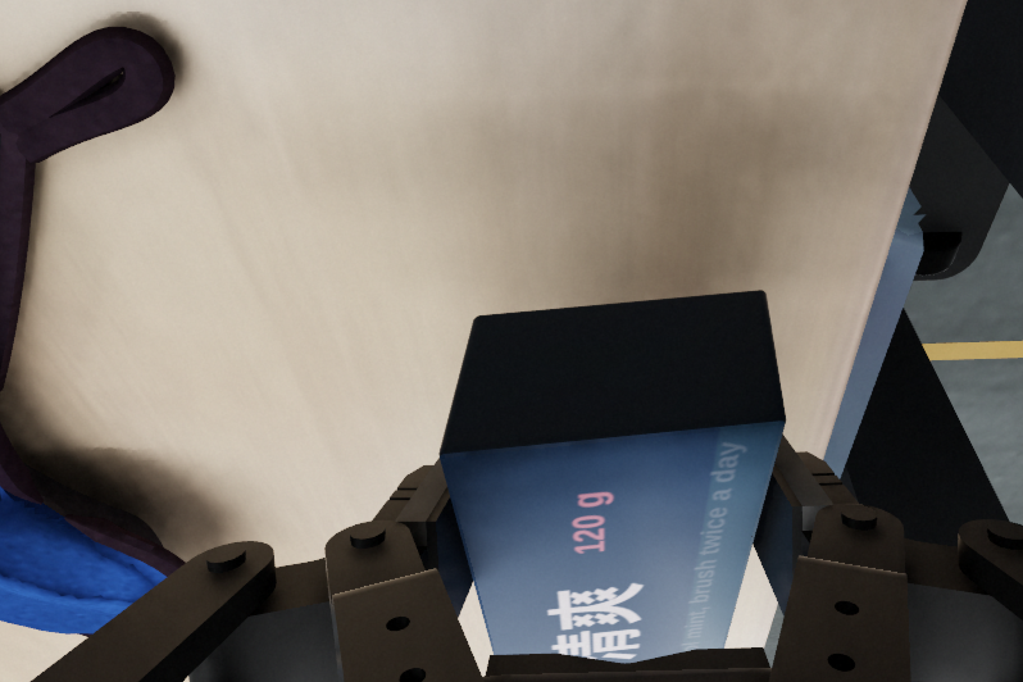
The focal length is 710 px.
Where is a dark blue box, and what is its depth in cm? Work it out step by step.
Pixel: (580, 454)
Endpoints: (450, 498), (772, 469)
Size in pixels = √((772 − 450)² + (498 − 469)²) = 323 px
Real size ≈ 5.2 cm
Distance from the camera = focal length × real size / size in pixels = 710 × 5.2 / 323 = 11.4 cm
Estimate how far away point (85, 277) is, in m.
0.173
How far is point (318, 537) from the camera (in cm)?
25.6
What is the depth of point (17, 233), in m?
0.156
